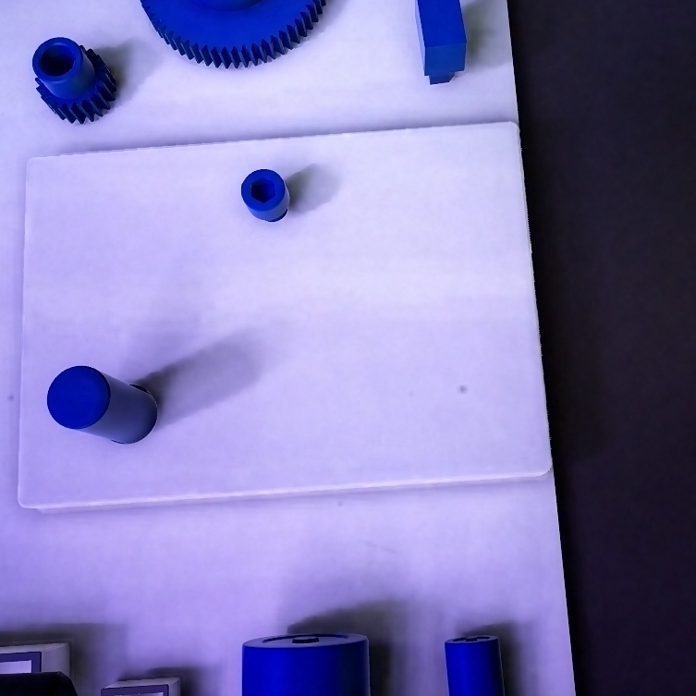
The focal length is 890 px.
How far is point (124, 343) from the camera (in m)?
0.258
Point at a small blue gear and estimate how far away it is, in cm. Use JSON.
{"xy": [84, 91], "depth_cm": 27.8}
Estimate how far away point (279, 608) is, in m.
0.254
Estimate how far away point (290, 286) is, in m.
0.260
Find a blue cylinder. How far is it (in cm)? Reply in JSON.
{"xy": [71, 398], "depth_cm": 21.9}
